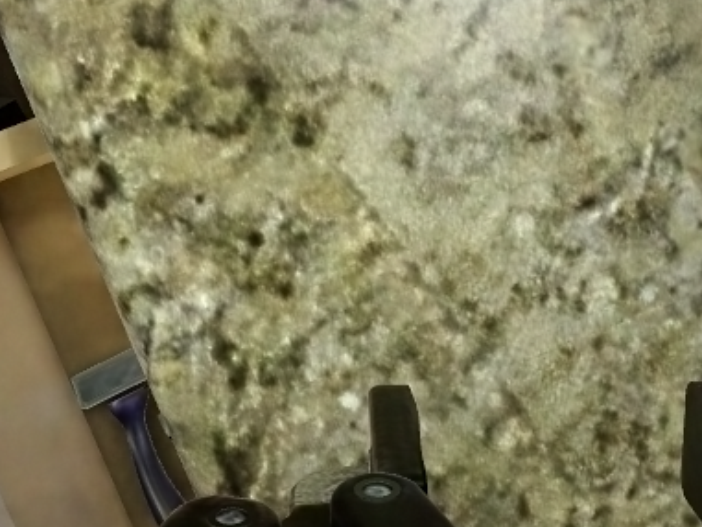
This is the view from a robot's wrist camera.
nearest to cam (the spot at pixel (x=35, y=10)|the spot at pixel (x=70, y=472)) ... The spot at pixel (x=35, y=10)
the spot at pixel (x=299, y=433) depth (from camera) ... 25.5 cm
the spot at pixel (x=561, y=35) depth value ... 24.5 cm
the spot at pixel (x=23, y=63) vs the purple razor at (x=150, y=474) closest ... The spot at pixel (x=23, y=63)
true distance the purple razor at (x=150, y=474) to the spot at pixel (x=299, y=433) ... 15.8 cm
the spot at pixel (x=478, y=386) distance to camera ... 25.8 cm
depth of the spot at pixel (x=315, y=126) ... 24.3 cm
